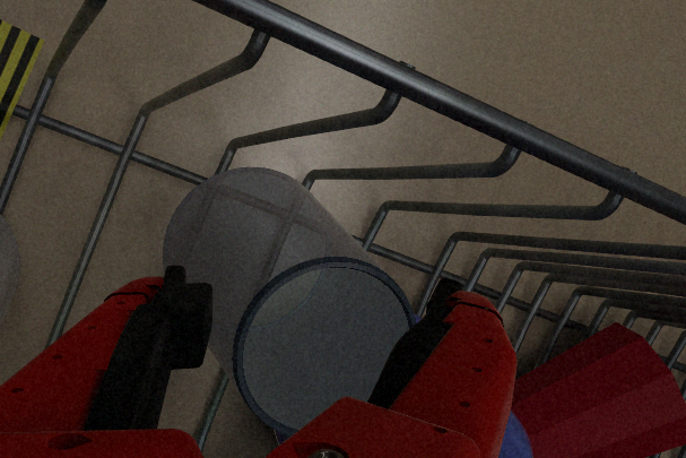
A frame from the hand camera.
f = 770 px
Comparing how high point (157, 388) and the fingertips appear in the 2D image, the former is lower.
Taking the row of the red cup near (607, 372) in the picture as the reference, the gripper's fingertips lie above it.
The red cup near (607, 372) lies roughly 4.9 inches from the fingertips.
